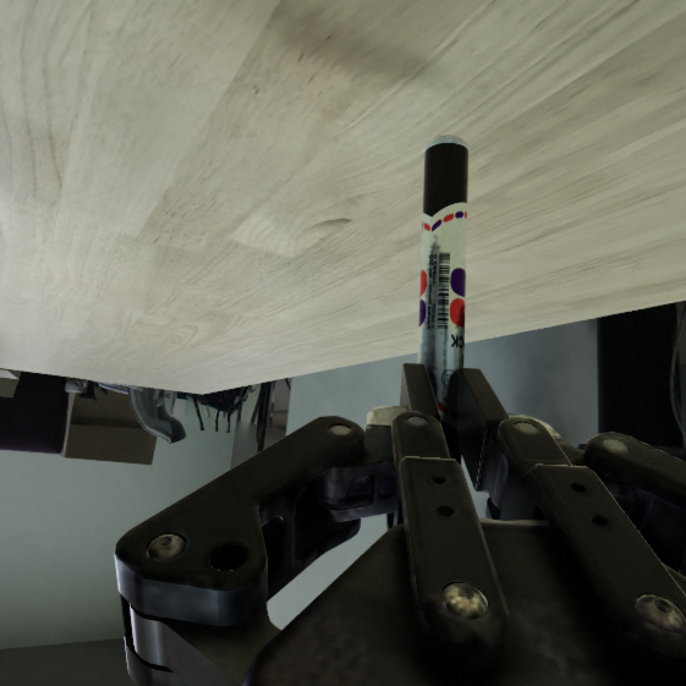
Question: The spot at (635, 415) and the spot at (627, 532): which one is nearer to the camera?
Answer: The spot at (627, 532), it seems.

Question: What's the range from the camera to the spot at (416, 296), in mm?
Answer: Estimated at 449 mm.

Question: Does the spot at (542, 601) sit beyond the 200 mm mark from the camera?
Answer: no

